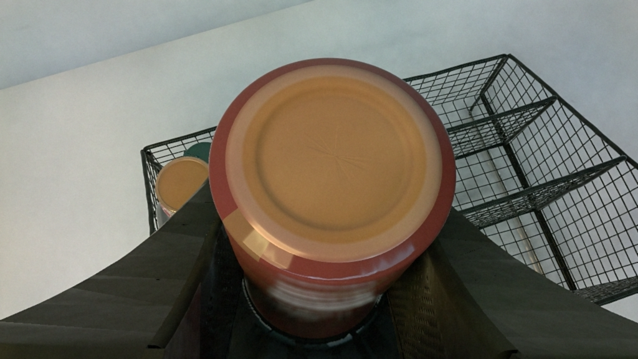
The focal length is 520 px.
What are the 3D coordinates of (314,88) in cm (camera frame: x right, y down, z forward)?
(-0.1, -1.2, 6.8)

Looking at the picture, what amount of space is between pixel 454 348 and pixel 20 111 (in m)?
0.64

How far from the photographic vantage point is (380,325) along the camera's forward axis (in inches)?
4.93

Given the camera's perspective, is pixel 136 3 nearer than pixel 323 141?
No

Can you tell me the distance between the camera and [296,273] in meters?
0.06

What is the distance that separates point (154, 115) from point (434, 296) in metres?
0.56

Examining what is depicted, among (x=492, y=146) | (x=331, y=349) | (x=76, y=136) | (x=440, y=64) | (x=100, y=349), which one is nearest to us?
(x=100, y=349)

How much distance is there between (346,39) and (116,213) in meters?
0.33

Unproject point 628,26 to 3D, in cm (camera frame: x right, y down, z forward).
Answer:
(39.0, -19.3, 65.9)

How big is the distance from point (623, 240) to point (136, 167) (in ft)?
1.76

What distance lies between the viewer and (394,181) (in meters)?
0.06

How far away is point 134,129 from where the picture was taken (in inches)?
23.19

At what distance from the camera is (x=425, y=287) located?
0.290 ft

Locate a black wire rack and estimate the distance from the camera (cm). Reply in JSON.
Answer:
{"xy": [600, 298], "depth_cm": 31.2}

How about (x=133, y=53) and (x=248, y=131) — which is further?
(x=133, y=53)

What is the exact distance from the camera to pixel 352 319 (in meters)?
0.10

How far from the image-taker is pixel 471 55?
63.7 cm

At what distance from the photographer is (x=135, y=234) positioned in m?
0.55
